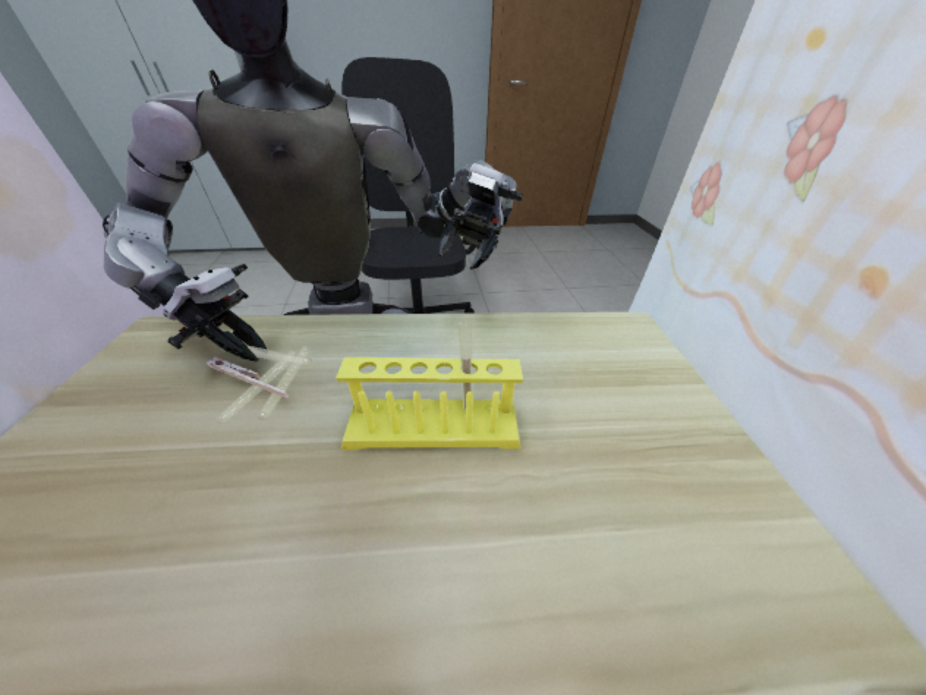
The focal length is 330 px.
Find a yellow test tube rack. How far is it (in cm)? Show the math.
Position in the image: (450, 427)
Edges: (353, 403), (514, 403)
Apparent size = 514 - 353 = 161 px
Actual size ≈ 21.7 cm
Depth = focal length · actual size / apparent size = 330 · 21.7 / 161 = 44.5 cm
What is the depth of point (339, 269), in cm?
64.3
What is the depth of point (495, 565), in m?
0.343
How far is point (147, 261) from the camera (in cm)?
41.9
